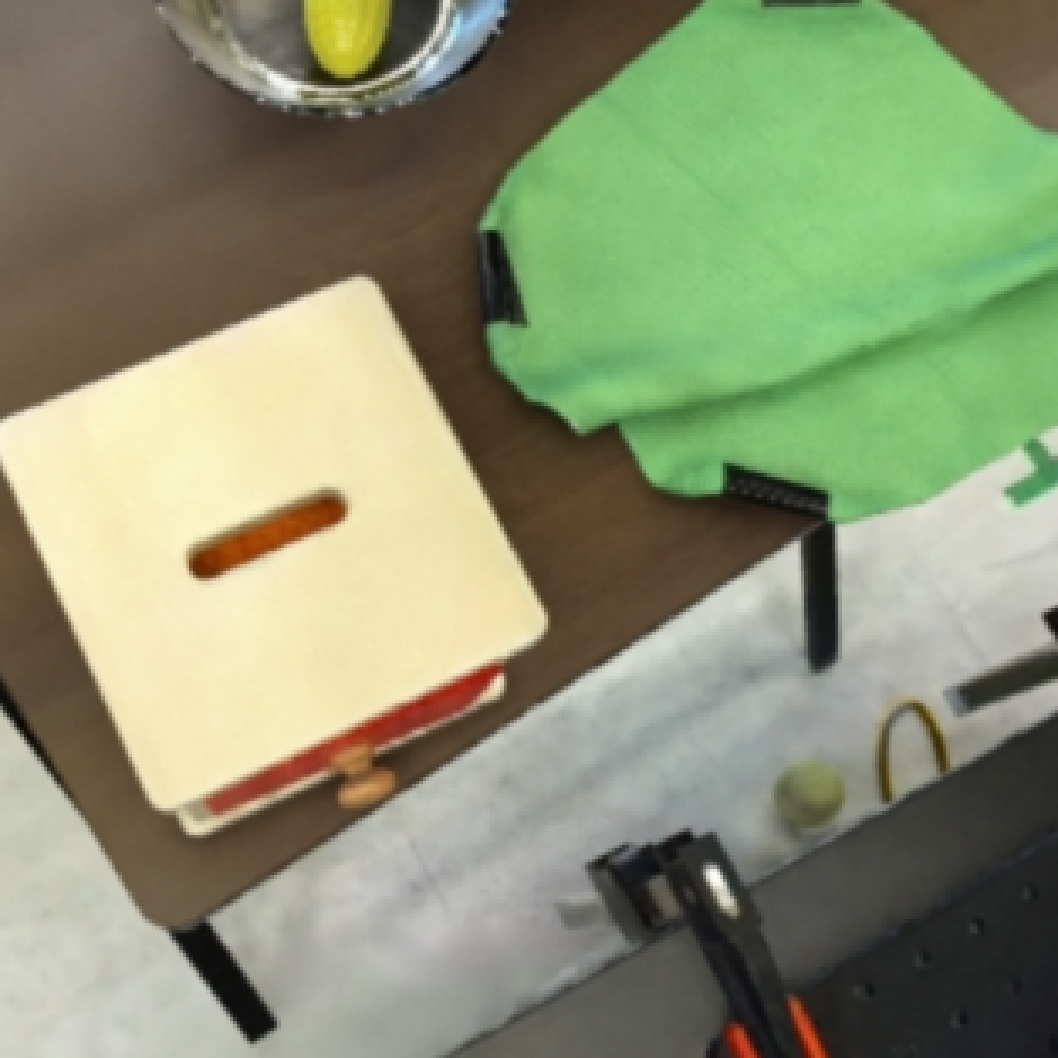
The span of the wooden box from edge to edge is 149 mm.
The green cloth has a width of 266 mm.
As for the wooden box and the green cloth, the farther away is the green cloth.
The segment joining the wooden box at pixel 353,407 and the green cloth at pixel 910,309 has a length of 297 mm.
